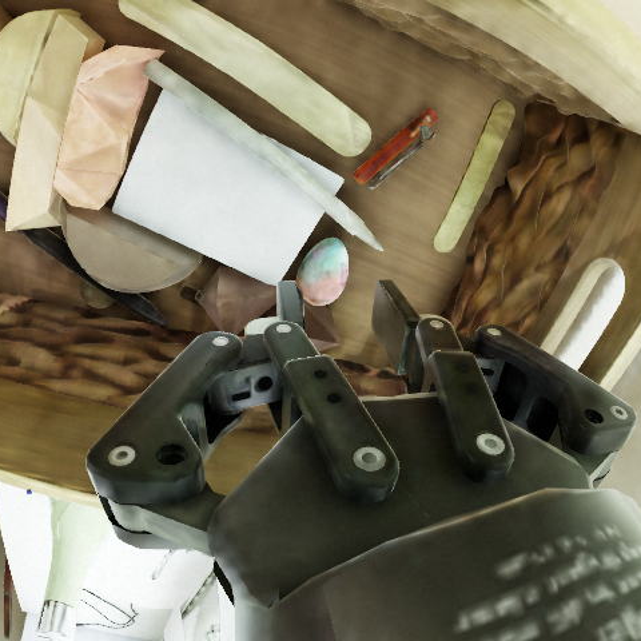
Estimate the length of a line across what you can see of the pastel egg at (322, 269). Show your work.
Actual size ≈ 2.4 cm
Opposite edges: (304, 258), (345, 285)
Size in the image = √((345 − 304)² + (285 − 258)²) = 49 px
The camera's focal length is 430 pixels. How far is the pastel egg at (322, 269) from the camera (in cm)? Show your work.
Depth = focal length × actual size ÷ size in the image = 430 × 2.4 ÷ 49 = 21.1 cm
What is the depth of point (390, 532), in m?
0.066
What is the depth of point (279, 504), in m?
0.072
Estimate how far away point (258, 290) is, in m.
0.198
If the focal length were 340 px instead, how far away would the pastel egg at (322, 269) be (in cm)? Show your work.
Depth = focal length × actual size ÷ size in the image = 340 × 2.4 ÷ 49 = 16.7 cm
